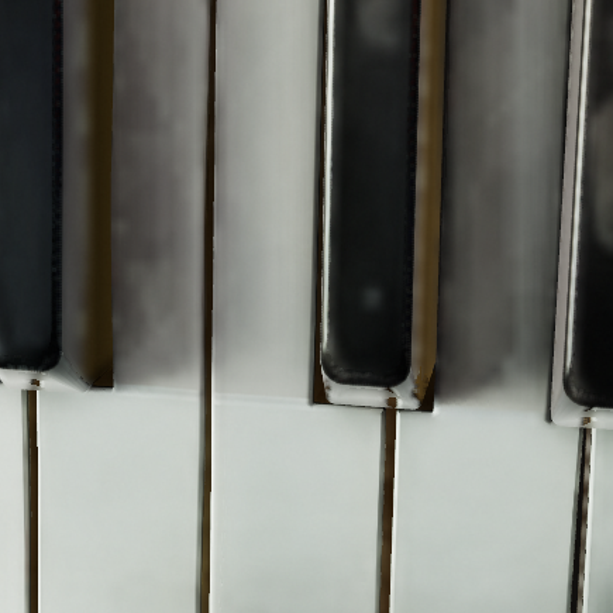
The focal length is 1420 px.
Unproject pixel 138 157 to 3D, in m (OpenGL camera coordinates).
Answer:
(-0.021, 0.019, -0.177)

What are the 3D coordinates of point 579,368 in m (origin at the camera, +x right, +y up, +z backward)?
(0.030, -0.007, -0.159)

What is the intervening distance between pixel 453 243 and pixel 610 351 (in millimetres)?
24

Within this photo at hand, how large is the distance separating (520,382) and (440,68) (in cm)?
4.2

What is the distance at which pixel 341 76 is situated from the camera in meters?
0.160

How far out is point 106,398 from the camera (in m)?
0.183

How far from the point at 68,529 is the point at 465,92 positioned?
77mm

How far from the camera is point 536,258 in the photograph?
170mm

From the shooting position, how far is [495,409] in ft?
0.573

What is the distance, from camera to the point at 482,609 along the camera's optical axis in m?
0.180

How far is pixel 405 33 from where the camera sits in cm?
15.8

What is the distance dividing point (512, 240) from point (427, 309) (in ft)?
0.048

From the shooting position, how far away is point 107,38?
180 mm

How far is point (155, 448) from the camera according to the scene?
18.4cm

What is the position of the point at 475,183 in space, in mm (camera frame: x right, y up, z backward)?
(20, 15, -170)

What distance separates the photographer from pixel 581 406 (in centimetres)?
16.1
